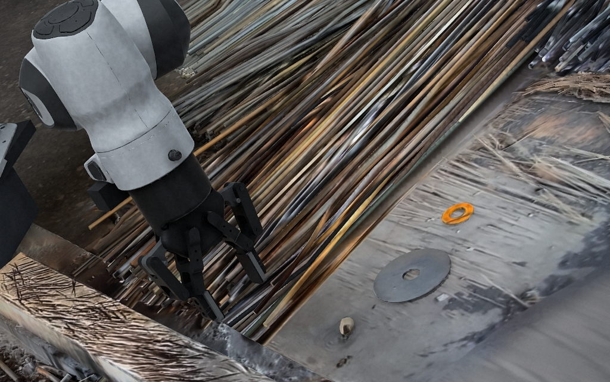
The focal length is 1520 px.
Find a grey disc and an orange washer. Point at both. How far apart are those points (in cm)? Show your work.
Grey disc: at (399, 287), depth ≈ 170.5 cm
Orange washer: at (452, 221), depth ≈ 177.2 cm
Gap in the image plane ≈ 9.8 cm
Depth gap = 177.2 - 170.5 = 6.7 cm
Distance = sqrt(gap in the image plane^2 + depth gap^2) = sqrt(9.8^2 + 6.7^2) = 11.9 cm
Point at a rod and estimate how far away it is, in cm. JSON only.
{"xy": [289, 148], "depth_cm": 192.6}
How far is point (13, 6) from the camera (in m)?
3.226
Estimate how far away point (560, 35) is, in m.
1.940
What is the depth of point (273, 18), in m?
2.531
